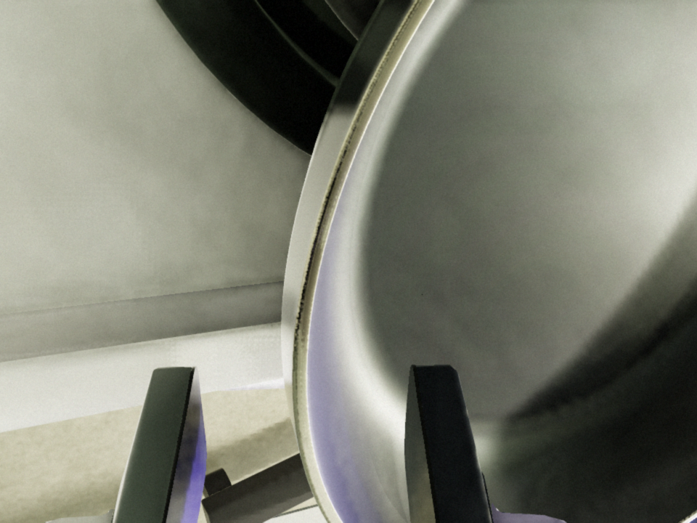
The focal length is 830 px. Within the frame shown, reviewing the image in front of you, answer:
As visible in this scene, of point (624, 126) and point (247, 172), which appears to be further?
point (624, 126)

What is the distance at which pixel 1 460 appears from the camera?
1.281 metres

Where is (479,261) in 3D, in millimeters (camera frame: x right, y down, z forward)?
(30, 0, 192)

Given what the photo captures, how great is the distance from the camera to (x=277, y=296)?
0.611 feet

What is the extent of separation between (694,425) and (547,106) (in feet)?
0.409

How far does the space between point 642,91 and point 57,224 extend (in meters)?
0.131

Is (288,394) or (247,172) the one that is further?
(247,172)

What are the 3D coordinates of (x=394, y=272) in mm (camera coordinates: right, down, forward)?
(10, 2, 180)

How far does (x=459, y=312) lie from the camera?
7.76 inches

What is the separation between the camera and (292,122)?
16.8cm

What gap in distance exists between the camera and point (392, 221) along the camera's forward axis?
0.568ft

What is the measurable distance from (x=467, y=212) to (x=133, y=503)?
0.105m

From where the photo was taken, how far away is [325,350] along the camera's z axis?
17.0 centimetres

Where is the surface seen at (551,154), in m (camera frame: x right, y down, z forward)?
(0.045, -0.024, 0.187)

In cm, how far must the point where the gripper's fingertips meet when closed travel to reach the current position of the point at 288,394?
1.3

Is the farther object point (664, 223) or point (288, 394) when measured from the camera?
point (664, 223)

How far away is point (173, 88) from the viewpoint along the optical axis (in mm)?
154

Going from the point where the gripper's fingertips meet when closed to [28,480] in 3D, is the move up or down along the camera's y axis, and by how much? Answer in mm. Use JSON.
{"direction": "down", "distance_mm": 329}

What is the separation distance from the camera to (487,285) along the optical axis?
197mm

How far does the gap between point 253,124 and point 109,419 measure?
4.172 ft

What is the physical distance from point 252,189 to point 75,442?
127.5 cm

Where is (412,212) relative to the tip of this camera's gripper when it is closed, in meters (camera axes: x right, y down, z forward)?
(0.020, -0.034, 0.043)

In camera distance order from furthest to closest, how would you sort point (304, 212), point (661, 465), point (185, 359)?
point (661, 465), point (185, 359), point (304, 212)

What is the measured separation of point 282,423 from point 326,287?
142.7 cm

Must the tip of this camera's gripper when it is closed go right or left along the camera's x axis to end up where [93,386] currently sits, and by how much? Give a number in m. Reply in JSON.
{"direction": "left", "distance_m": 0.048}

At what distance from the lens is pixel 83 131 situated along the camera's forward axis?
0.491 ft

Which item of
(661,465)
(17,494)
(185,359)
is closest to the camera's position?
(185,359)
